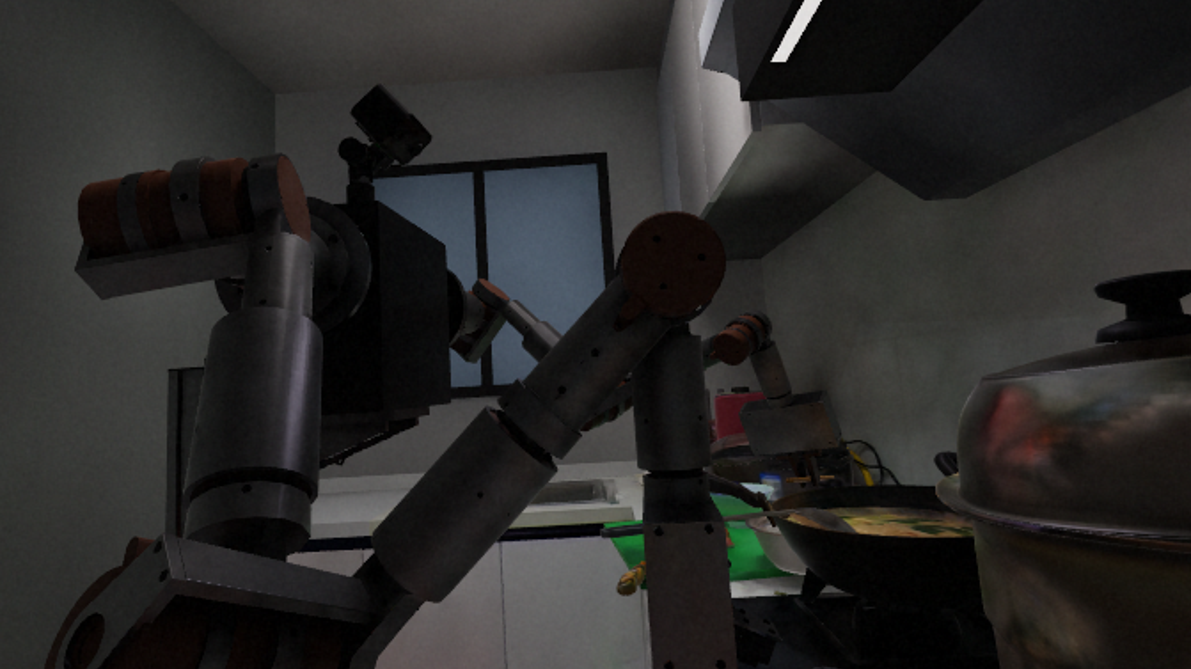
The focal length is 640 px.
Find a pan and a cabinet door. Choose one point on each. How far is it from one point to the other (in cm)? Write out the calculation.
Pan: pixel (952, 577), depth ≈ 69.3 cm
Cabinet door: pixel (547, 600), depth ≈ 182.6 cm
Gap in the image plane ≈ 73.7 cm
Depth gap = 182.6 − 69.3 = 113.3 cm
Straight-line distance = √(gap in the image plane² + depth gap²) = √(73.7² + 113.3²) = 135.2 cm
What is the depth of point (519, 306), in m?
1.33
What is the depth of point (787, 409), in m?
1.05
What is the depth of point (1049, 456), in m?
0.38
